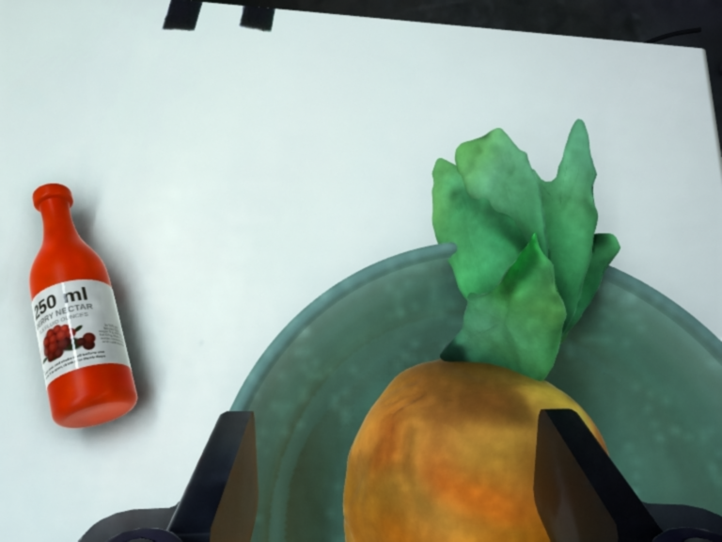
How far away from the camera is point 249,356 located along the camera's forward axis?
0.900 ft

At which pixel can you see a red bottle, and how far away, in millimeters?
(65,262), 258 millimeters

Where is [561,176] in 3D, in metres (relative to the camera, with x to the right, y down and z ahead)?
(0.063, -0.030, 0.195)

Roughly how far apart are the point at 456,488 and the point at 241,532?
2.81 inches

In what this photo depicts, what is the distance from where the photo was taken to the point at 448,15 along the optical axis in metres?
1.402

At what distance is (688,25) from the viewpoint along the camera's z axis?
1.396 m

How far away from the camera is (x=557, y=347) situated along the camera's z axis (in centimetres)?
17.2

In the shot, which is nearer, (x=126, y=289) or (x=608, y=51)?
(x=126, y=289)

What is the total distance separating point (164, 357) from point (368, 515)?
0.451 feet

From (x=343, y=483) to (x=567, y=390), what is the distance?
0.297ft

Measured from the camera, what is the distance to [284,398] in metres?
0.195

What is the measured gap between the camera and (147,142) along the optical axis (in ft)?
1.052

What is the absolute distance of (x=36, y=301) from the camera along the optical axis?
254mm

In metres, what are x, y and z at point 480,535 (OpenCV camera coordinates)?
(0.030, 0.066, 0.156)

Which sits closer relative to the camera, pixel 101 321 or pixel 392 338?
pixel 392 338

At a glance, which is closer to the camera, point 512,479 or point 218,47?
point 512,479

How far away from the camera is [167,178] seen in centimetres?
31.2

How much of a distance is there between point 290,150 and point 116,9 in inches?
5.58
